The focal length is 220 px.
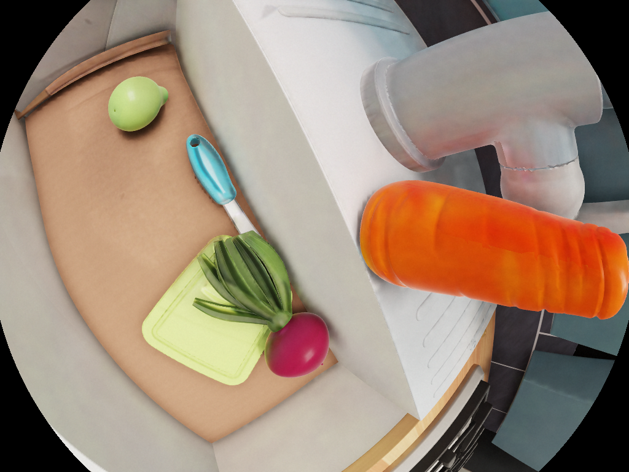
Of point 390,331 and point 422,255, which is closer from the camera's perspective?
point 422,255

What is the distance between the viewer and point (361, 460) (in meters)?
0.085

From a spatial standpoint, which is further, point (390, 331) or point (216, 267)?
point (216, 267)

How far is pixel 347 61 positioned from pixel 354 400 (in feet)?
0.653

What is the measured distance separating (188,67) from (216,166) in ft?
0.302

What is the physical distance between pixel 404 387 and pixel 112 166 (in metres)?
0.219

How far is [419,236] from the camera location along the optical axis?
45mm

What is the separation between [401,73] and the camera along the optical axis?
0.179 ft

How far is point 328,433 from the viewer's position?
114 mm

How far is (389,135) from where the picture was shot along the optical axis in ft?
0.211

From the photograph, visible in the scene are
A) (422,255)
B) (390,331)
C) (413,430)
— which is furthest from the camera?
(413,430)

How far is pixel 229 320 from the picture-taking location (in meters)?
0.126

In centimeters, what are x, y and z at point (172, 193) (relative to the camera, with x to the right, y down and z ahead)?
(-9.1, -2.7, 12.1)

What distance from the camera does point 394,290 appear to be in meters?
0.072

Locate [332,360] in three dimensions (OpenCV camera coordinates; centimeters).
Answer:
(1.6, 11.0, 17.7)

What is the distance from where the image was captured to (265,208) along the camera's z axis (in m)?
0.118

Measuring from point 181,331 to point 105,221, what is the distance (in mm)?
88

